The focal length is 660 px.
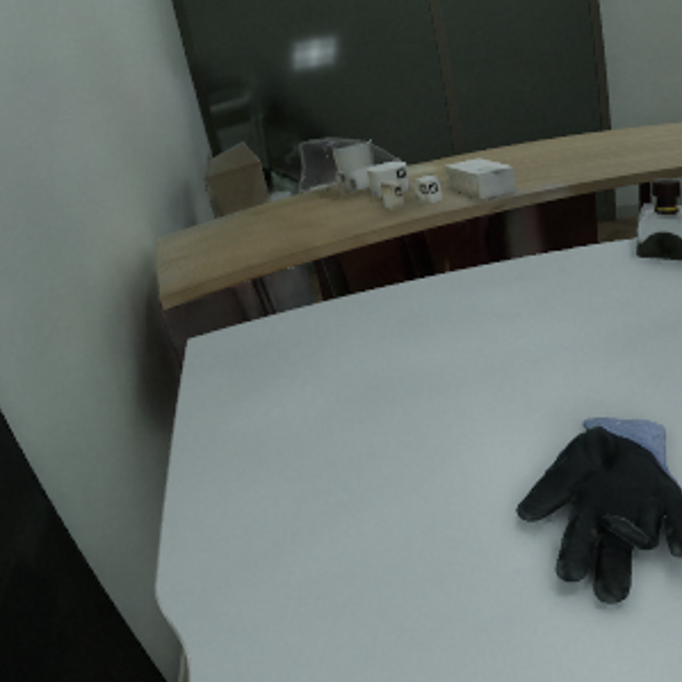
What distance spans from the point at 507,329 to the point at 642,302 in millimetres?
167

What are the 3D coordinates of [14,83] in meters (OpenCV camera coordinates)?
(-0.594, -0.499, 1.076)

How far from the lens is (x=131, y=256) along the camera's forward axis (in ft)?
5.180

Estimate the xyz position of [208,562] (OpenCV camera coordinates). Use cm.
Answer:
(-10.1, 16.2, 47.0)

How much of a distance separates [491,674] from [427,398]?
30.9cm

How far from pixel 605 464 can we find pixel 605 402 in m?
0.113

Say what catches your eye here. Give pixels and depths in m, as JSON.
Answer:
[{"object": "translucent container", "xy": [315, 156], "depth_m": 1.631}, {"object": "stop button", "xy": [676, 231], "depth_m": 0.787}, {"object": "white box", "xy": [471, 174], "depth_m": 1.370}]

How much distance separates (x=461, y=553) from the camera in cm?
42.3

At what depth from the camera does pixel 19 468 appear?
2.713 ft

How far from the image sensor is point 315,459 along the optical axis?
1.834ft

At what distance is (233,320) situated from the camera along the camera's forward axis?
1.455m

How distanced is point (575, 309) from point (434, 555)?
40.1 centimetres

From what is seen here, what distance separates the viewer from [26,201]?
1.061 meters

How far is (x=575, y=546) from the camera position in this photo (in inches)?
15.08

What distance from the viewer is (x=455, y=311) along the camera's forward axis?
771 millimetres
